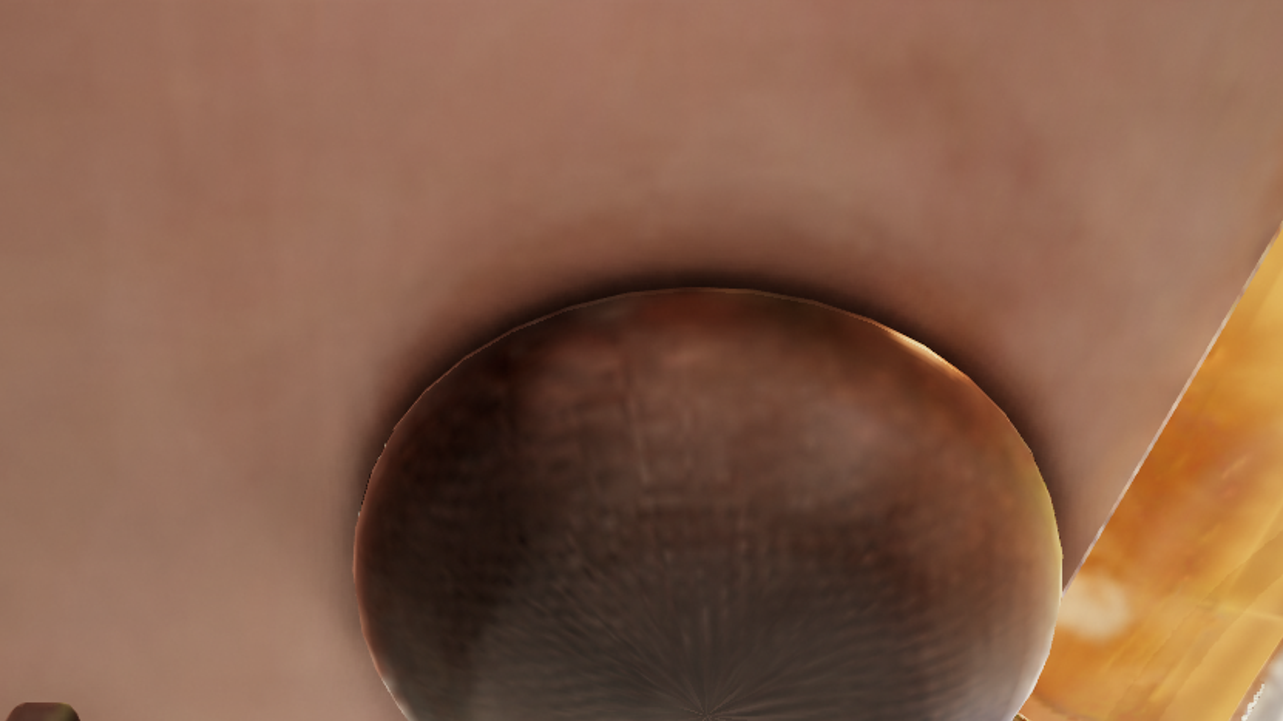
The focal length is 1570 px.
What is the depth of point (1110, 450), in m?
0.119
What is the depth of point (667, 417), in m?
0.104
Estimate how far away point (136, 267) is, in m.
0.109
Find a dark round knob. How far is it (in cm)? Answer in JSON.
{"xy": [760, 508], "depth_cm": 10.5}
